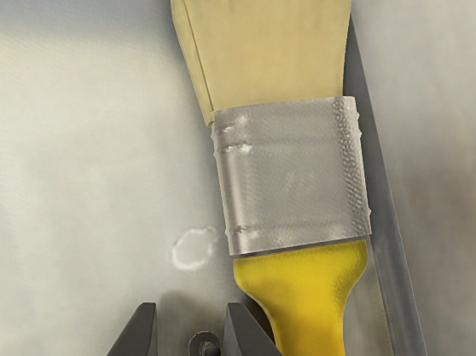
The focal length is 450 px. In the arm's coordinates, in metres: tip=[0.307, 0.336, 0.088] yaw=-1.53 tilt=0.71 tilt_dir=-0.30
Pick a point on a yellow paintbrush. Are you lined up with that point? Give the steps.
Yellow paintbrush: at (278, 169)
Where the gripper would land if it went straight down: (178, 317)
Gap right in the picture ≈ 0.018 m
Gap up in the picture ≈ 0.032 m
Picture right, in the arm's axes = (cos(yaw), sin(yaw)) = (cos(-1.53), sin(-1.53)) = (0.041, -0.999)
Picture up, in the arm's axes = (-sin(yaw), cos(yaw)) = (0.999, 0.041)
Move = gap right × picture right + gap up × picture up = 0.018 × (0.041, -0.999) + 0.032 × (0.999, 0.041) = (0.033, -0.017) m
Goal = tip + move = (0.307, 0.336) + (0.033, -0.017) = (0.340, 0.319) m
Distance to move = √(0.033² + (-0.017)²) = 0.037 m
Lined up (within 0.02 m)? 0.037 ≥ 0.02, so no
